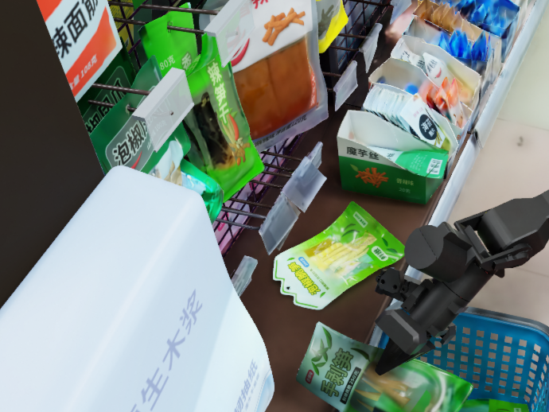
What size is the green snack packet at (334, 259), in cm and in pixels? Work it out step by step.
True size ≈ 20.1 cm
Edge pixels: (287, 295), (381, 225)
Size in the image = √((381 − 287)² + (295 − 225)²) = 117 px
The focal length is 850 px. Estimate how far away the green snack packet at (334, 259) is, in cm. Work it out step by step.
Depth = focal length × true size / size in the image = 850 × 20.1 / 117 = 146.0 cm
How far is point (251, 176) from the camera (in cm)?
111.4
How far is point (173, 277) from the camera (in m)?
0.50
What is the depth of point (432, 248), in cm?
101.8
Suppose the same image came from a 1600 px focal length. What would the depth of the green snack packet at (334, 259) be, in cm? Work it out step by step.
Depth = focal length × true size / size in the image = 1600 × 20.1 / 117 = 274.9 cm
